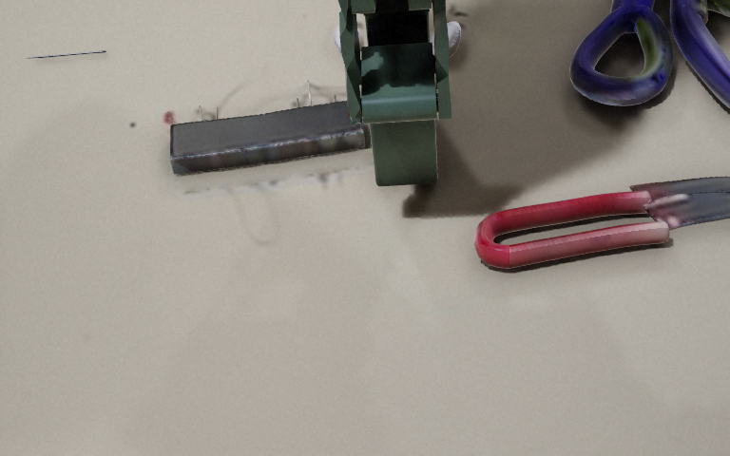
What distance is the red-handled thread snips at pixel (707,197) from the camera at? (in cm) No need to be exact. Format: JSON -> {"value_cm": 40}
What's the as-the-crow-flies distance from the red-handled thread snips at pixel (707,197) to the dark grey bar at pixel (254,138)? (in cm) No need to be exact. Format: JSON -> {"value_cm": 17}
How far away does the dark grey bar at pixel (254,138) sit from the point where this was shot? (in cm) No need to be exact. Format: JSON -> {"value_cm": 44}
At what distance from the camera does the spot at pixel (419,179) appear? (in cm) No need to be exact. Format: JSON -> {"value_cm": 42}
